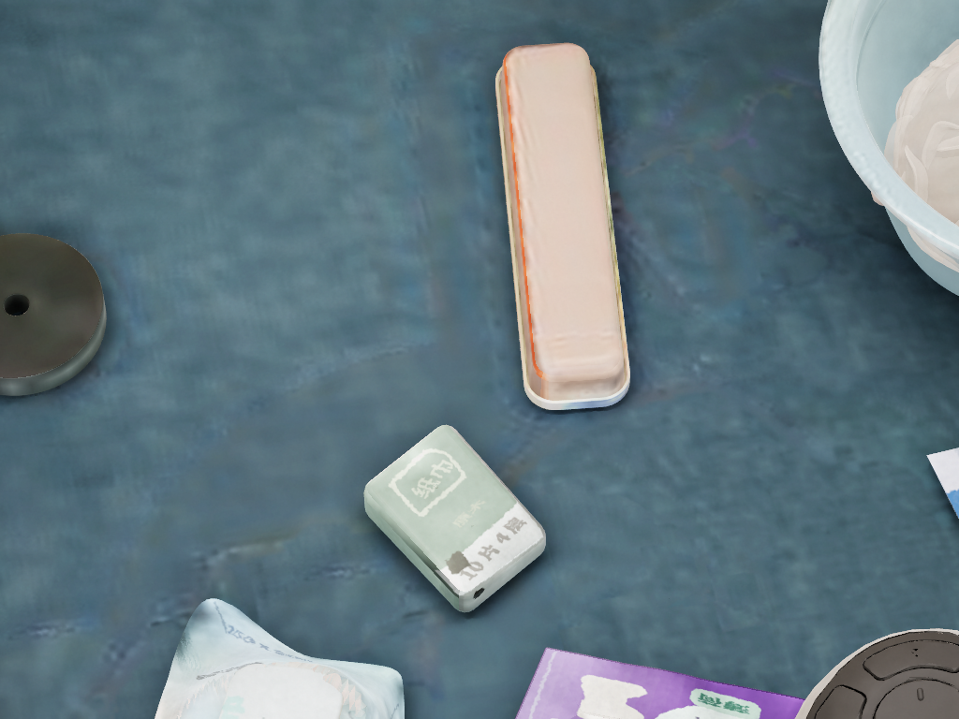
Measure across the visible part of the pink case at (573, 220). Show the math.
Physical size ≈ 4.5 cm
Opposite edges: (514, 226), (607, 217)
Size in the image = sqrt((607 - 514)^2 + (226 - 217)^2) = 93 px
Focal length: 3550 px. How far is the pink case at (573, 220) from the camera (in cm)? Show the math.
Depth = focal length * physical size / size in the image = 3550 * 4.5 / 93 = 171.8 cm
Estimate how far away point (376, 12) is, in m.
1.790
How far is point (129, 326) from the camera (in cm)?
169.0
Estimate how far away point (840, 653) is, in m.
1.595
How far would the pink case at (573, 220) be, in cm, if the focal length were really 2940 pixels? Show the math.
Depth = focal length * physical size / size in the image = 2940 * 4.5 / 93 = 142.3 cm
